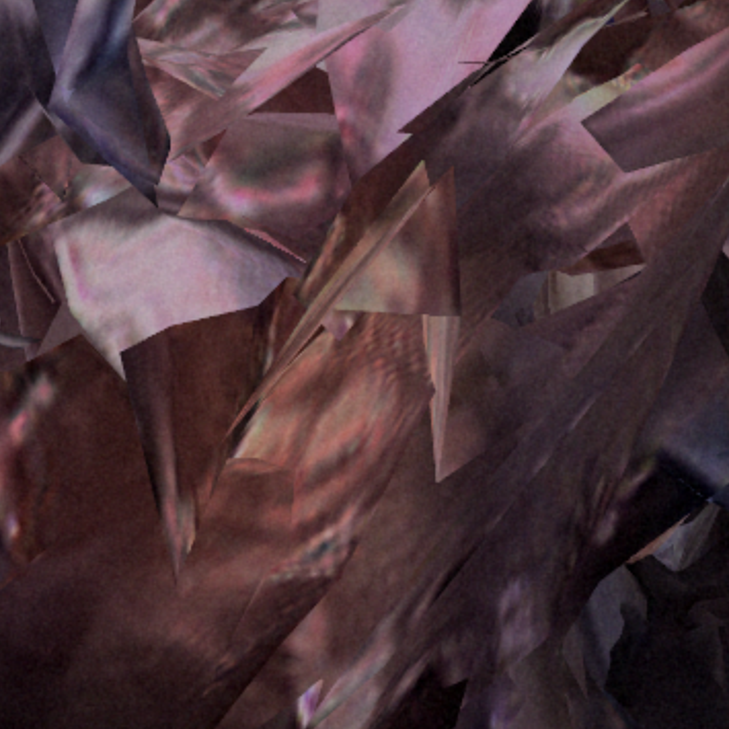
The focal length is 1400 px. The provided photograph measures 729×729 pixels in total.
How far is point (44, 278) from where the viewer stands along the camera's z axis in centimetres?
33.3

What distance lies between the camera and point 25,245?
34.1 cm

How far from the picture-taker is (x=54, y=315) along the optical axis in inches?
12.98

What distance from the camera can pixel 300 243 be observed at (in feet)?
0.944

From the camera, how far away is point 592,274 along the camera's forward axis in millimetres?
314

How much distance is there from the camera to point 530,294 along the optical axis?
10.62 inches

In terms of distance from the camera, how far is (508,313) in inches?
10.72
